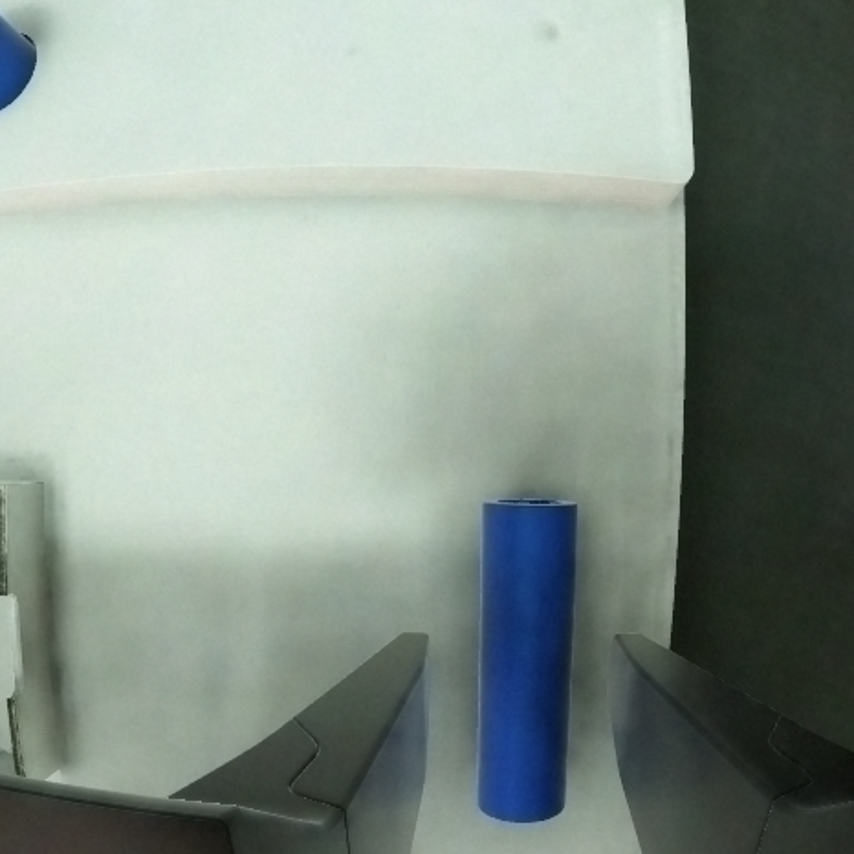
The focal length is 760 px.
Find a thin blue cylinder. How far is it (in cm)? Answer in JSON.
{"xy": [521, 754], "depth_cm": 10.8}
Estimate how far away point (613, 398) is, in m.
0.120
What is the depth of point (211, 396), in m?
0.120
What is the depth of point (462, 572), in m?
0.122
